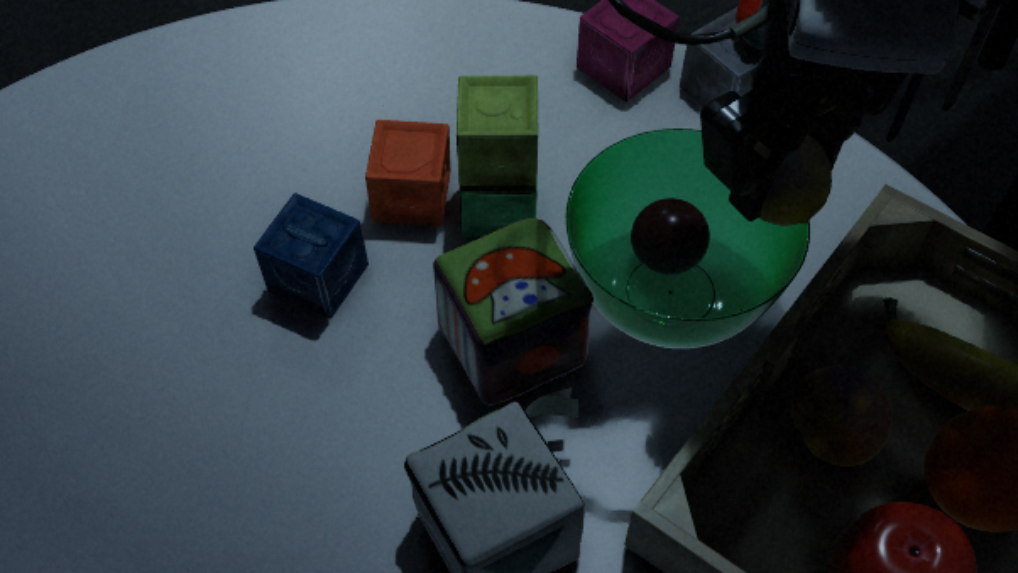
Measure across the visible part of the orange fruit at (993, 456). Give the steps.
True span ≈ 7.2 cm
Endpoints: (993, 406), (993, 532)
Apparent span = 532 - 406 = 126 px
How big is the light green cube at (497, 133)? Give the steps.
True span ≈ 7.3 cm
Endpoints: (497, 76), (497, 185)
Apparent span = 185 - 76 = 109 px
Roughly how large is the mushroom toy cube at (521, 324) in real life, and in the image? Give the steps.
True span ≈ 10.7 cm
Endpoints: (481, 238), (549, 381)
Apparent span = √((549 - 481)² + (381 - 238)²) = 158 px
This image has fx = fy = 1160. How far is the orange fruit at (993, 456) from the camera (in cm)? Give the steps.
Depth = focal length · true span / apparent span = 1160 · 7.2 / 126 = 66.3 cm
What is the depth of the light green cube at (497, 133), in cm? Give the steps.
Depth = focal length · true span / apparent span = 1160 · 7.3 / 109 = 77.7 cm
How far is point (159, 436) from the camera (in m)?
0.77
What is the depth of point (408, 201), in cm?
82.9
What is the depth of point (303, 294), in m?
0.81
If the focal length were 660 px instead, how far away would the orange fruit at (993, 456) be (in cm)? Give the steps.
Depth = focal length · true span / apparent span = 660 · 7.2 / 126 = 37.7 cm
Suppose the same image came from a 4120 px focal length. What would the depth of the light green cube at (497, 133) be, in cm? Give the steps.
Depth = focal length · true span / apparent span = 4120 · 7.3 / 109 = 275.9 cm
